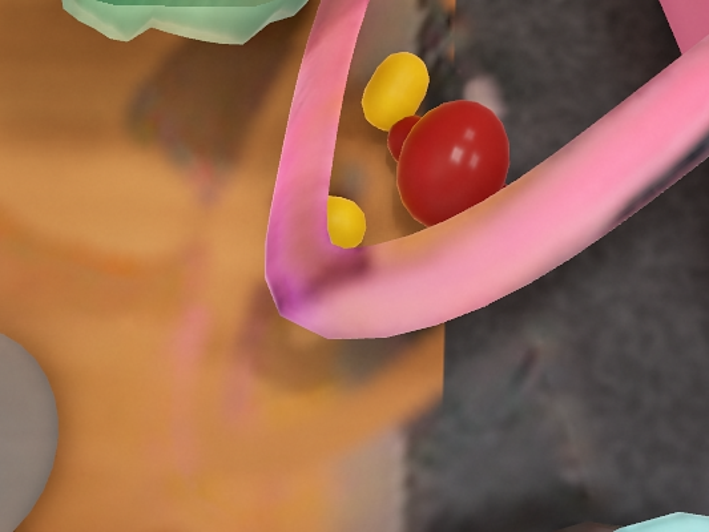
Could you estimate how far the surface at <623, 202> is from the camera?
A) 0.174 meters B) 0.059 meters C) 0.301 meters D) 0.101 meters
D)

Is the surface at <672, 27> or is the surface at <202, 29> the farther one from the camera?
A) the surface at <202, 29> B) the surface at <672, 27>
B)

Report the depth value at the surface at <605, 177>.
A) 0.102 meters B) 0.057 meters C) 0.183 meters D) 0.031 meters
A)

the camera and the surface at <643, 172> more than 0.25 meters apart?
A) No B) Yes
A)

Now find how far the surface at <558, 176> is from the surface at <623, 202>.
0.010 meters

